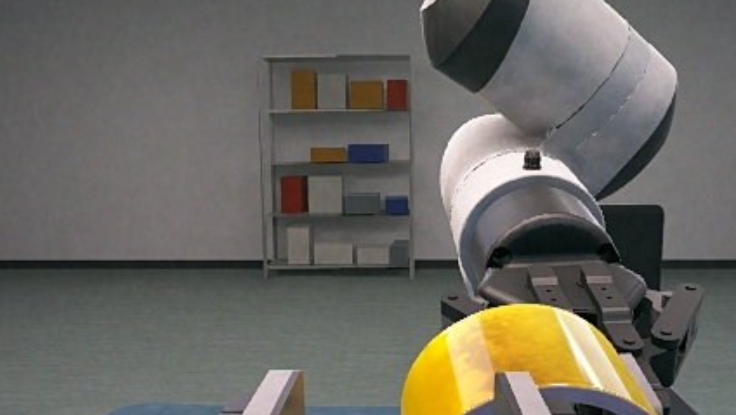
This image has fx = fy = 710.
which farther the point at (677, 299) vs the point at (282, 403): The point at (677, 299).
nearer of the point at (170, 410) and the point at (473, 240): The point at (473, 240).
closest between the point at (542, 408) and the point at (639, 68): The point at (542, 408).
